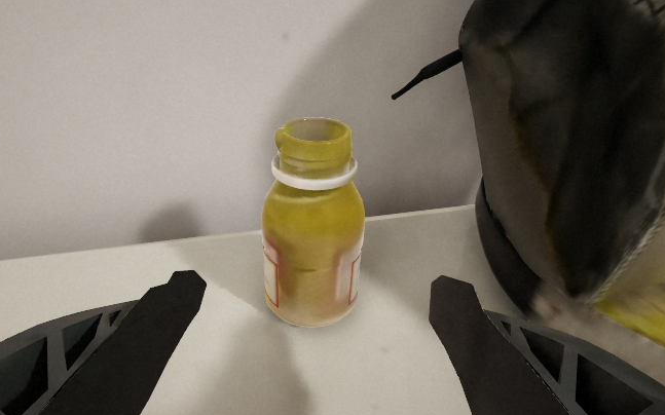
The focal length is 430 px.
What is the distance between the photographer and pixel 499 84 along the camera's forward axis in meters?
0.174

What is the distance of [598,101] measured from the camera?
140mm

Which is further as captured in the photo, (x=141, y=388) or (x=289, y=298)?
(x=289, y=298)

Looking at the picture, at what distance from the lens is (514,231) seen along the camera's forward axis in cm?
19.1

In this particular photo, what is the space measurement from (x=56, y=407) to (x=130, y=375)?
0.081 ft

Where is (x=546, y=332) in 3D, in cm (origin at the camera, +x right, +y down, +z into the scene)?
(4.4, 2.6, 9.1)

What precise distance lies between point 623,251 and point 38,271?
0.246 meters

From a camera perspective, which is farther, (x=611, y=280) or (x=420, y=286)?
(x=420, y=286)

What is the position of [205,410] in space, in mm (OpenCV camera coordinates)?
(-44, 69, 146)

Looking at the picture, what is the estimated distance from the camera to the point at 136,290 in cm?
19.2

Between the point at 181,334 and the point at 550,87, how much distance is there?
0.470 ft

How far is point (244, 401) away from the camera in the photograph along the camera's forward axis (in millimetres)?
150

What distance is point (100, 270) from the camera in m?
0.202

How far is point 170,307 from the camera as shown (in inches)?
4.06

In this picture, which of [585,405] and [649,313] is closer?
[585,405]

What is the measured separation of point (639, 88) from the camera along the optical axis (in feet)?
0.436
